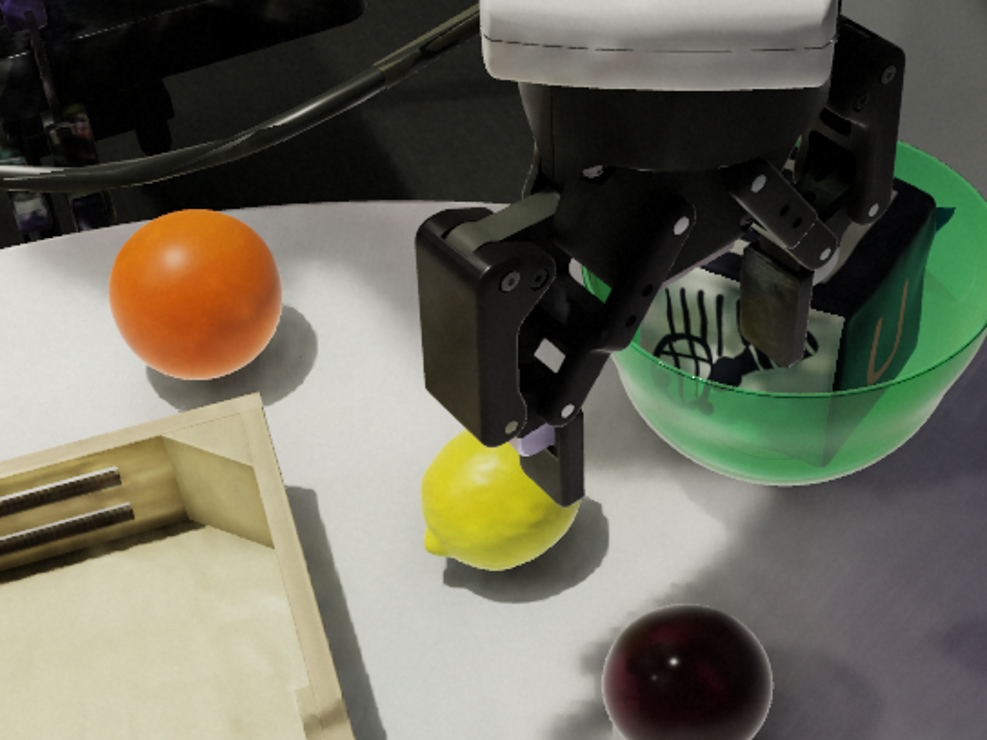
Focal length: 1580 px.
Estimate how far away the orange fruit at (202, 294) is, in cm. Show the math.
Physical size ≈ 7.0 cm
Endpoints: (109, 294), (283, 294)
Size in pixels = 283 - 109 = 174 px
Distance from the camera = focal length · physical size / size in pixels = 1580 · 7.0 / 174 = 63.6 cm
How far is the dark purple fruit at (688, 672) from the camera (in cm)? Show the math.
Physical size ≈ 5.4 cm
Endpoints: (603, 672), (772, 672)
Size in pixels = 772 - 603 = 169 px
Distance from the camera = focal length · physical size / size in pixels = 1580 · 5.4 / 169 = 50.5 cm
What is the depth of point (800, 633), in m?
0.55
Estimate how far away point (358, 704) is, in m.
0.55
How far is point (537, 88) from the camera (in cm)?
36.4
